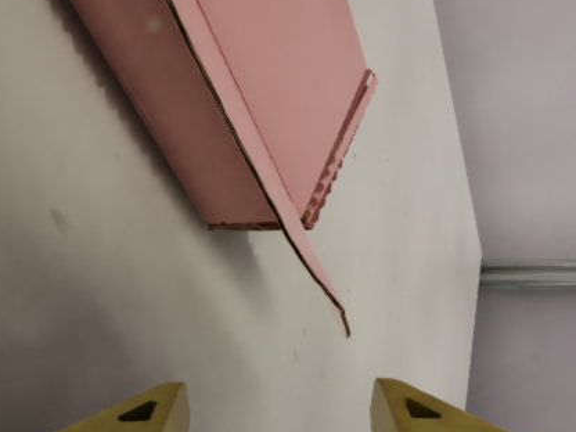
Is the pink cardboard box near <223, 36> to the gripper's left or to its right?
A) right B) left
B
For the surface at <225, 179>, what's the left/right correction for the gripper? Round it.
left by 2 cm
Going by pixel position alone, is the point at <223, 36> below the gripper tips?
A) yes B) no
B
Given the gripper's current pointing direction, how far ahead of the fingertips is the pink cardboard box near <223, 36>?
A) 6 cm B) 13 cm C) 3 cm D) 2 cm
A
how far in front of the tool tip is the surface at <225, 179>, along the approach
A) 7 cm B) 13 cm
A
